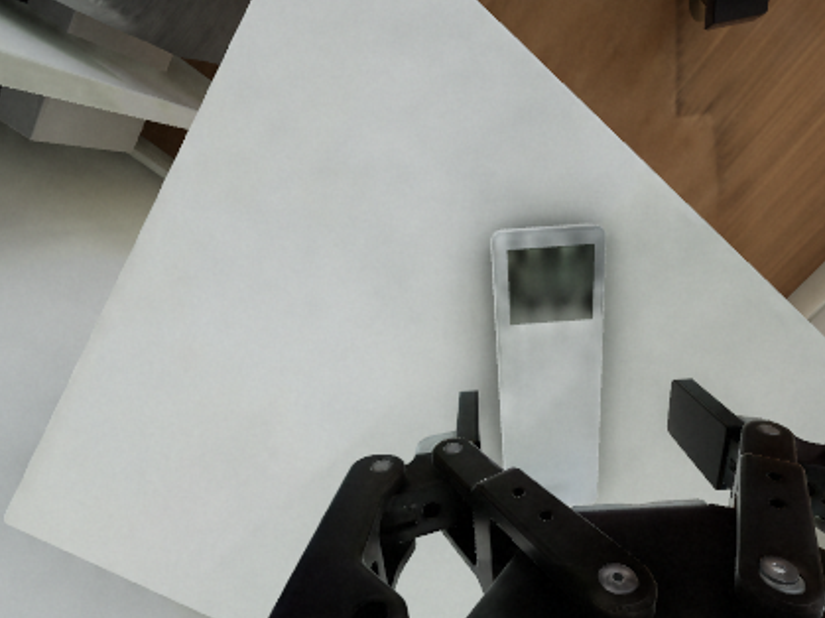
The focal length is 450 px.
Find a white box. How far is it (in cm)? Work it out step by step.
Position in the image: (550, 282)
Opposite edges: (498, 365), (602, 365)
Apparent size = 602 - 498 = 104 px
Real size ~ 4.1 cm
Distance = focal length * real size / apparent size = 450 * 4.1 / 104 = 17.7 cm
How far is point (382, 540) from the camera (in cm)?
11.5
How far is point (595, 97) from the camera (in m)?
0.71
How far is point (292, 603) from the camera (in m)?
0.08
